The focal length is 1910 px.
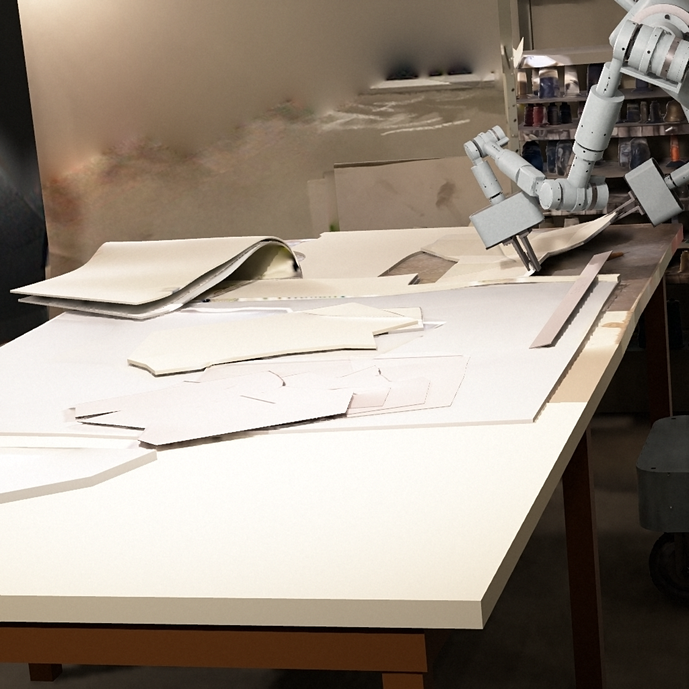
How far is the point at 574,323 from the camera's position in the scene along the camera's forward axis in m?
3.954

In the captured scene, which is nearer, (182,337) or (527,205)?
(182,337)

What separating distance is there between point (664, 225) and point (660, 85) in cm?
125.8

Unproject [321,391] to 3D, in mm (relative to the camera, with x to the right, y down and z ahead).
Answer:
(-42, 88, 3523)

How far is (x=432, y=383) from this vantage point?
3550 millimetres

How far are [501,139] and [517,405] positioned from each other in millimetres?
1227

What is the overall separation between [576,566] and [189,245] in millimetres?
1371

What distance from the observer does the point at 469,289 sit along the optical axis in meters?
4.426

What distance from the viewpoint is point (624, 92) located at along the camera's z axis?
582.2 centimetres

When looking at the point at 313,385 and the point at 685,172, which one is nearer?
the point at 313,385

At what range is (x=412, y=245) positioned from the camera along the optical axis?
5151 millimetres

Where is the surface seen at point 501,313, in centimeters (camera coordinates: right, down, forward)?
(33.9, -6.6, 411.8)

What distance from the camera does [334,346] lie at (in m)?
3.906

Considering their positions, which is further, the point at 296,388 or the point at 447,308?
the point at 447,308

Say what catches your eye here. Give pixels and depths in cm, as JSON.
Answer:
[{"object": "off-white card template", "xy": [236, 402], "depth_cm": 351.1}, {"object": "long flat strip", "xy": [580, 283], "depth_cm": 430.9}]

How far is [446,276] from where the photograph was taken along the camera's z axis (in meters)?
4.609

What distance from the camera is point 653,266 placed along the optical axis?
459.0cm

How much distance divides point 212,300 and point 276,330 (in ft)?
1.653
